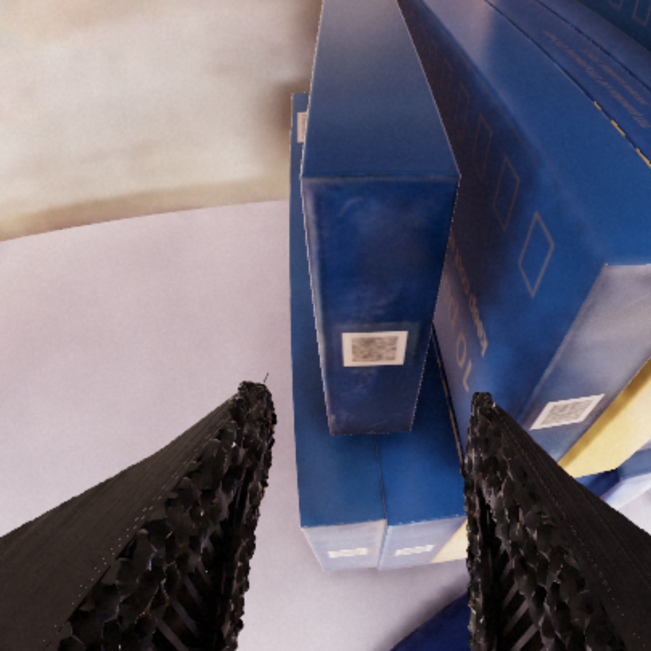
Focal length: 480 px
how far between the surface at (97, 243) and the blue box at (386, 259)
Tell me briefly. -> Straight line: 356 mm.
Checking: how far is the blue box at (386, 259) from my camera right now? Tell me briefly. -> It's 90 mm away.
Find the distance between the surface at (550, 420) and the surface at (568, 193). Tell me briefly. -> It's about 57 mm.
